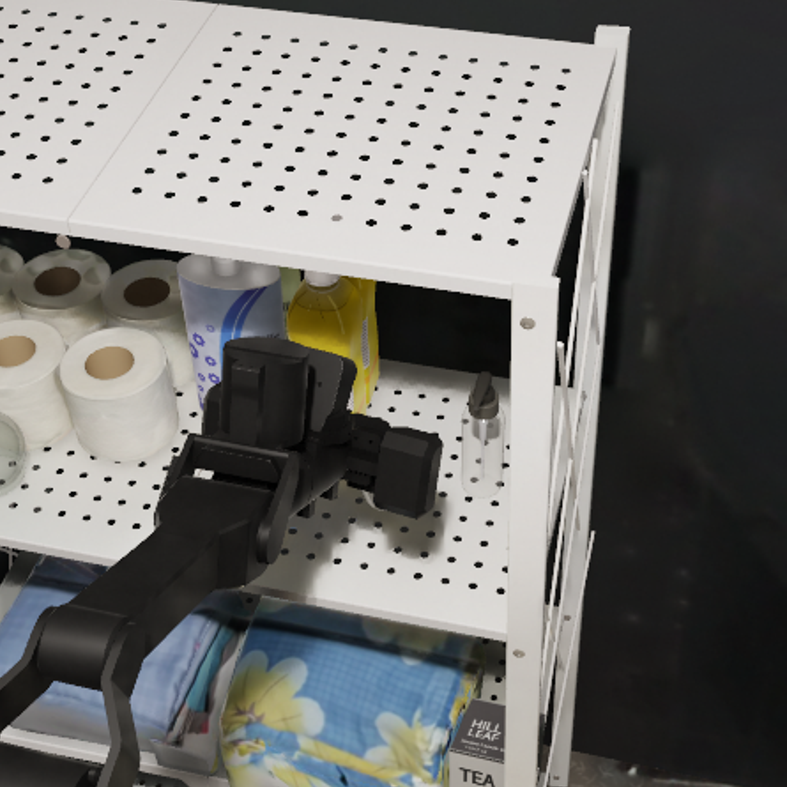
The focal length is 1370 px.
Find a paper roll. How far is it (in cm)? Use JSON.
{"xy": [112, 379], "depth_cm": 130.3}
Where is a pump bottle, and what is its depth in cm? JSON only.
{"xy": [481, 428], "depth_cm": 123.5}
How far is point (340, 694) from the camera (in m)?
1.436
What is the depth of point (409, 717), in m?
1.447
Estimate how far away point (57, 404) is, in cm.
134.2
